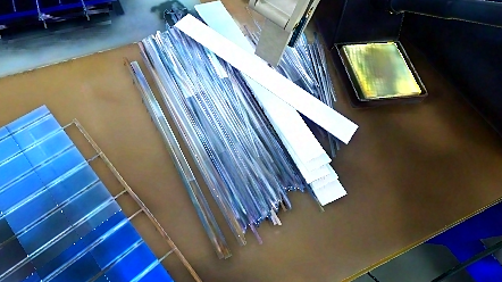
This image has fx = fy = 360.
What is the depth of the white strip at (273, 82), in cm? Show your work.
Physical size ~ 18.4 cm
Edges: (180, 20), (352, 135)
Apparent size = sqrt((352 - 180)**2 + (135 - 20)**2) = 207 px
Depth = focal length * physical size / apparent size = 360 * 18.4 / 207 = 32.0 cm
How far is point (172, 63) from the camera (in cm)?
32.0
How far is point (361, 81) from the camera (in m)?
0.33
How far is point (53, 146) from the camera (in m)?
0.27
